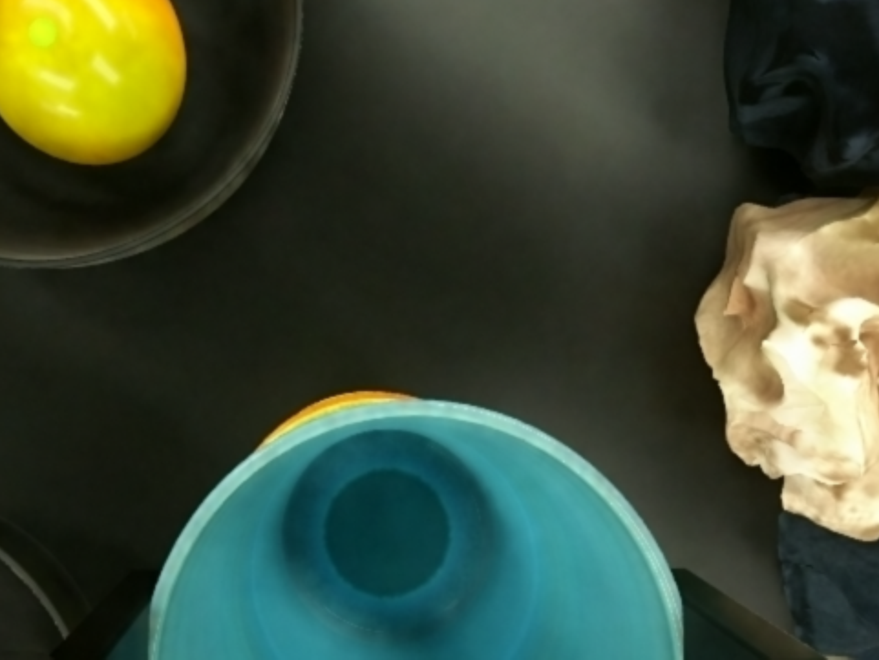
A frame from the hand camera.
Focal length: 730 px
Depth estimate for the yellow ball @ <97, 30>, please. 23 cm
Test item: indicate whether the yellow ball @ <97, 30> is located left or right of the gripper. left
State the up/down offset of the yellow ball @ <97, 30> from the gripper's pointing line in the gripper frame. up: 15 cm
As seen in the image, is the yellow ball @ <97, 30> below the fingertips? no
